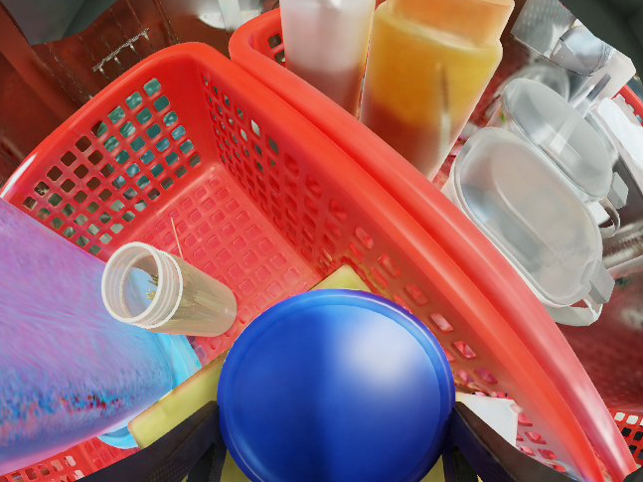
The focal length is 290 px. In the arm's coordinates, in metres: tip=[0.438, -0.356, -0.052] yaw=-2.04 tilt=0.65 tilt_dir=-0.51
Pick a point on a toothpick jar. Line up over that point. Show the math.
Toothpick jar: at (195, 294)
Where the gripper would land: (334, 415)
Offset right in the image ≈ -0.066 m
Offset up in the image ≈ 0.045 m
Image right, in the arm's axes = (cos(yaw), sin(yaw)) = (cos(-2.04), sin(-2.04)) = (-0.452, -0.892)
Image up, in the arm's axes = (-sin(yaw), cos(yaw)) = (0.892, -0.452)
Move = offset right · image right + offset up · image up = -0.066 · (-0.452, -0.892) + 0.045 · (0.892, -0.452) = (0.070, 0.039) m
Goal = tip + move = (0.438, -0.356) + (0.070, 0.039) = (0.508, -0.317) m
Length of the move = √(0.070² + 0.039²) = 0.080 m
Lined up before the move (within 0.02 m)? 0.080 ≥ 0.02, so no
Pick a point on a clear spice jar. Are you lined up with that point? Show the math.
Clear spice jar: at (521, 109)
Where the gripper would land: (334, 415)
Offset right in the image ≈ 0.110 m
Offset up in the image ≈ 0.152 m
Image right, in the arm's axes = (cos(yaw), sin(yaw)) = (cos(-2.04), sin(-2.04)) = (-0.452, -0.892)
Image up, in the arm's axes = (-sin(yaw), cos(yaw)) = (0.892, -0.452)
Move = offset right · image right + offset up · image up = 0.110 · (-0.452, -0.892) + 0.152 · (0.892, -0.452) = (0.086, -0.167) m
Goal = tip + move = (0.438, -0.356) + (0.086, -0.167) = (0.524, -0.523) m
Length of the move = √(0.086² + (-0.167)²) = 0.188 m
Lined up (within 0.02 m)? 0.188 ≥ 0.02, so no
